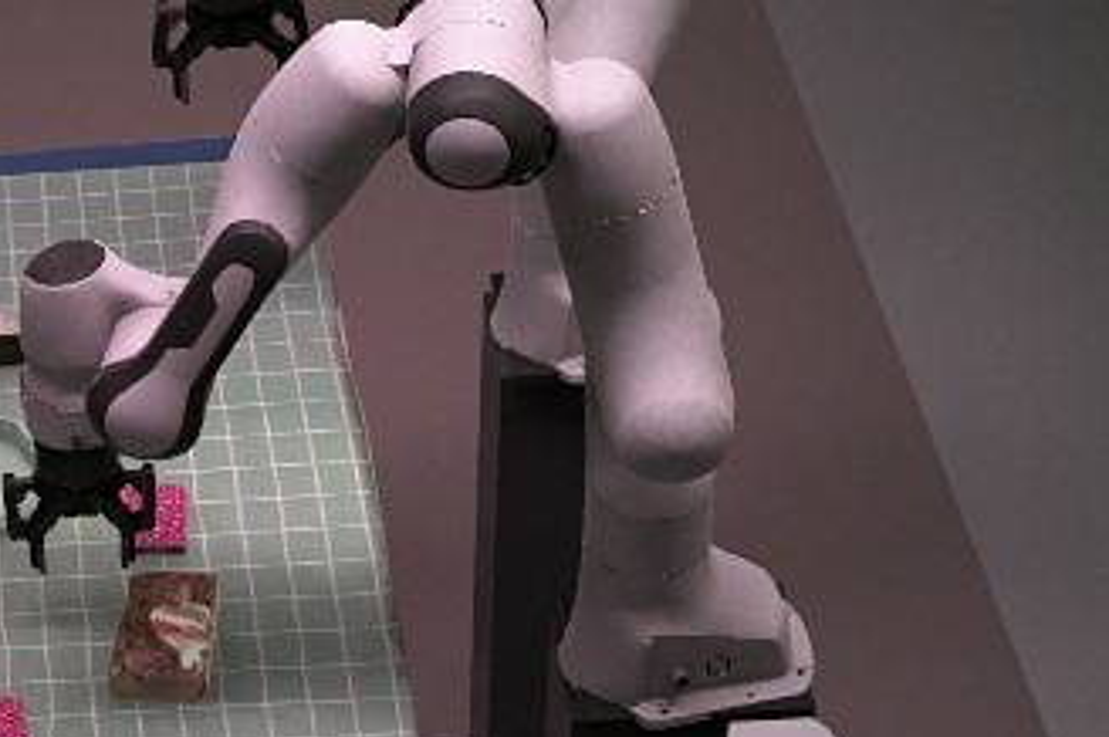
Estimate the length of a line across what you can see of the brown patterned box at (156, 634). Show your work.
True size ≈ 8.5 cm
Endpoints: (119, 630), (212, 640)
Size in the image = √((212 - 119)² + (640 - 630)²) = 94 px
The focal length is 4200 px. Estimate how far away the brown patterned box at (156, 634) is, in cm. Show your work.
Distance from the camera = focal length × true size / size in the image = 4200 × 8.5 / 94 = 379.8 cm
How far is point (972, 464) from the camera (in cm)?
506.4
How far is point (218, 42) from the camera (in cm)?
390.8
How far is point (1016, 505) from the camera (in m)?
5.00
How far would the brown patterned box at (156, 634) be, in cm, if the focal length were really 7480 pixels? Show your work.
Distance from the camera = focal length × true size / size in the image = 7480 × 8.5 / 94 = 676.4 cm
